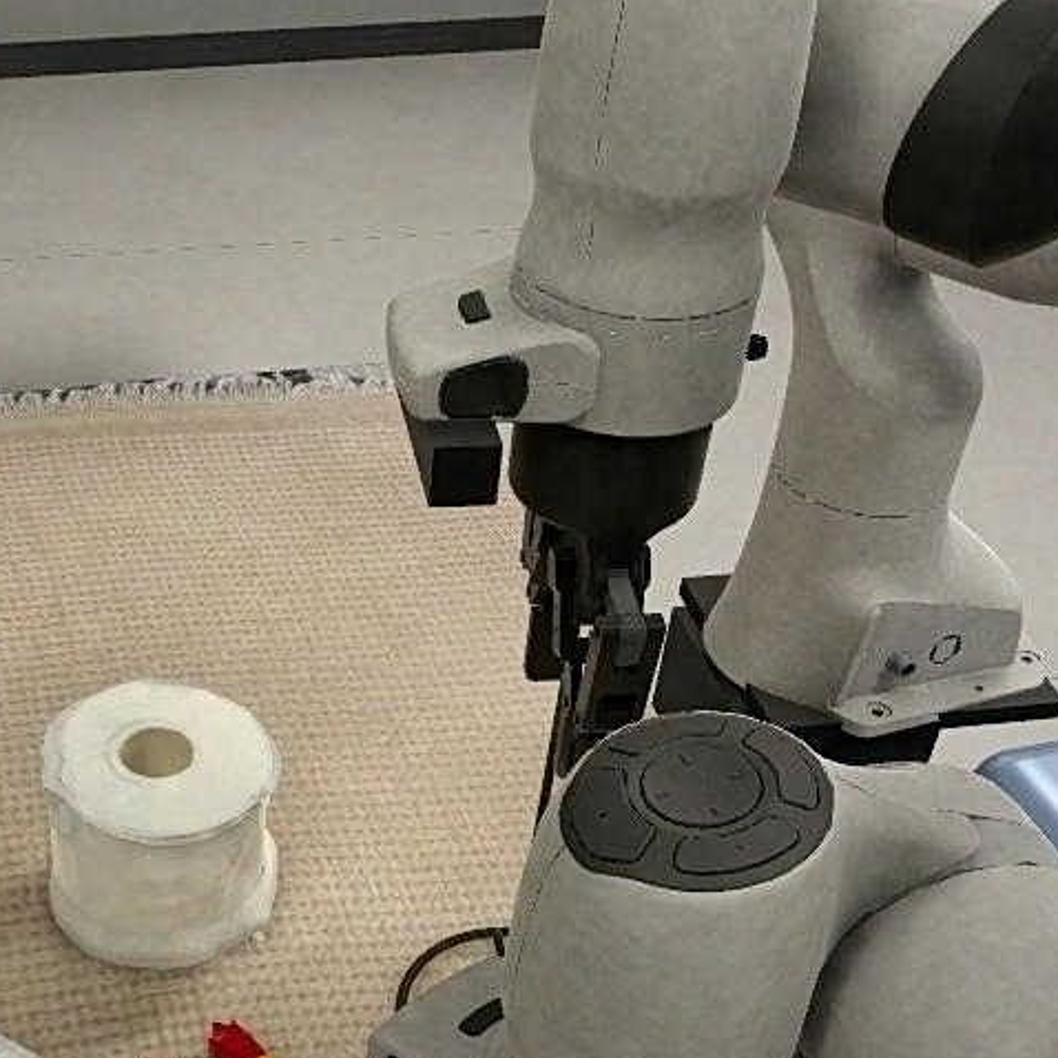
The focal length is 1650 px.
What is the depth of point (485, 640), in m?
1.133
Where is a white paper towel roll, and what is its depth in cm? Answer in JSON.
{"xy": [206, 857], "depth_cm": 85.8}
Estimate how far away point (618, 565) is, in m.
0.633
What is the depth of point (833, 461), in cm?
98.3
